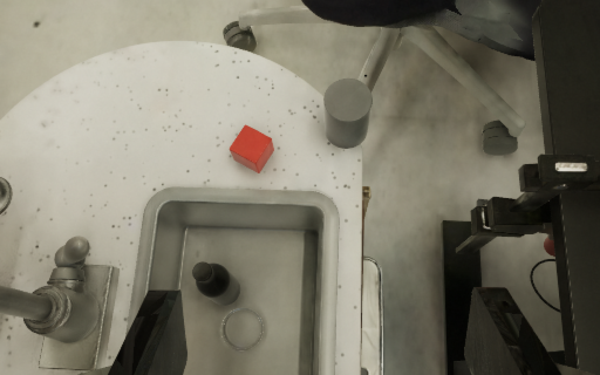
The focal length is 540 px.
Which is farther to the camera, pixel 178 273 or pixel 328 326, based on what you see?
pixel 178 273

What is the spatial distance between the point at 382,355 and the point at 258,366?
5.71 inches

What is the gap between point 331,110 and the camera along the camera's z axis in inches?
18.64

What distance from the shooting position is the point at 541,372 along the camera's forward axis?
99mm

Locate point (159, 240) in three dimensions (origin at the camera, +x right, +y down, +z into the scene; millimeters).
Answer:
(-134, 51, 516)

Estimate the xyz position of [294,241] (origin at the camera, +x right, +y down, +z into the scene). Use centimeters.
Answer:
(-0.6, 5.8, 56.9)

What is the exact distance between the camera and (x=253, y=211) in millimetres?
529

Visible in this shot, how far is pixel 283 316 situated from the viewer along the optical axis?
0.544m

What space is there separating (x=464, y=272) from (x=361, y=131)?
0.605 m

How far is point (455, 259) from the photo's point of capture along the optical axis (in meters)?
1.017

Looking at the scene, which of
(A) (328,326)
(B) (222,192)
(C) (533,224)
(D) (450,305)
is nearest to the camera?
(C) (533,224)

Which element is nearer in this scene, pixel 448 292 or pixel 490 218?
pixel 490 218

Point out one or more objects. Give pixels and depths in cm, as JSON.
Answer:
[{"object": "tap spout", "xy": [19, 302], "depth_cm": 37.2}, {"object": "grey cylinder", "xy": [354, 103], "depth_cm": 47.5}, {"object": "red block", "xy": [243, 151], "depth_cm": 50.1}, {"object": "chair", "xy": [428, 40], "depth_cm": 103.1}, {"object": "tap lever", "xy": [70, 257], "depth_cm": 42.0}, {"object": "black bottle", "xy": [222, 293], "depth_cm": 49.2}]

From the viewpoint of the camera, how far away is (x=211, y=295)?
0.488 metres

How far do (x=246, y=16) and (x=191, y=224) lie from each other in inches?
26.77

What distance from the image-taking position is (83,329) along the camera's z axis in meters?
0.448

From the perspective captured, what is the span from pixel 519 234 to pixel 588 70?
5.23 inches

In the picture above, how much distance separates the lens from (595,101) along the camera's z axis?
1.246ft
